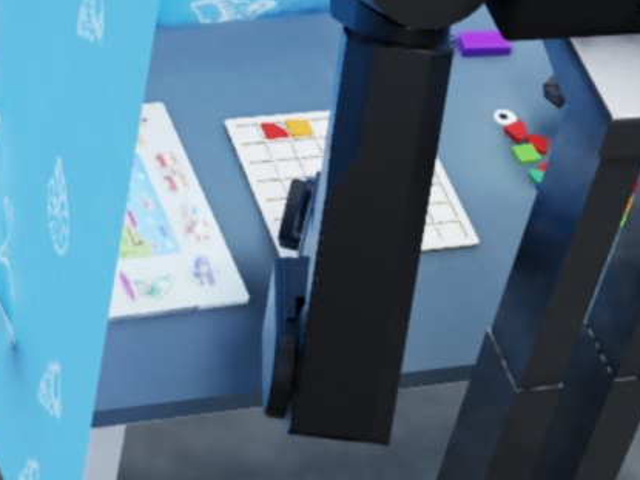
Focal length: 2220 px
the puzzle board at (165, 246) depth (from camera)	2.24 metres
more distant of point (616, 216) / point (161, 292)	point (161, 292)
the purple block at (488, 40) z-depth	2.56 metres
